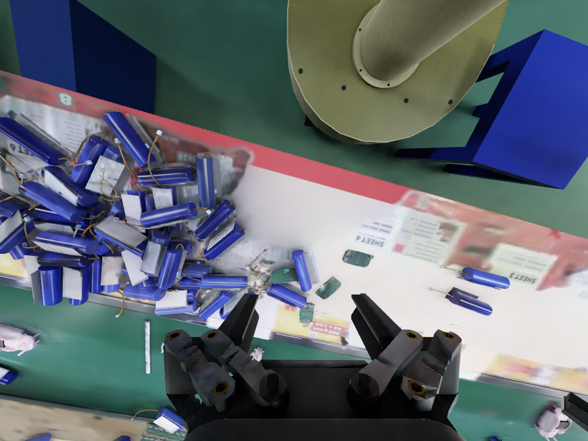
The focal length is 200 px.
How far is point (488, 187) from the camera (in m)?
1.01
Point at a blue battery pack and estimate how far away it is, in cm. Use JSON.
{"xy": [167, 417], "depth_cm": 41.8}
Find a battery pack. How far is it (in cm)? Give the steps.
Location: (153, 264)
Edge pixels: (148, 276), (161, 231)
Apparent size = √((161 − 148)² + (276 − 231)²) = 47 px
Actual size ≈ 6.6 cm
Distance = focal length × actual size ÷ apparent size = 200 × 6.6 ÷ 47 = 28.1 cm
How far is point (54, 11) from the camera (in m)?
0.52
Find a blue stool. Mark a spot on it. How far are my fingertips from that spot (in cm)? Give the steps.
Where the fingertips would meet: at (304, 299), depth ≈ 18.1 cm
Blue stool: at (550, 66), depth ≈ 47.2 cm
Ahead = object depth − fingertip depth = 47.2 − 18.1 = 29.1 cm
Right of the fingertips ≈ 60.9 cm
Down from the fingertips ≈ -44.2 cm
Straight-line distance = √(ahead² + right² + down²) = √(29.1² + 60.9² + (-44.2)²) = 80.7 cm
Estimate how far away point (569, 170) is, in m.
0.55
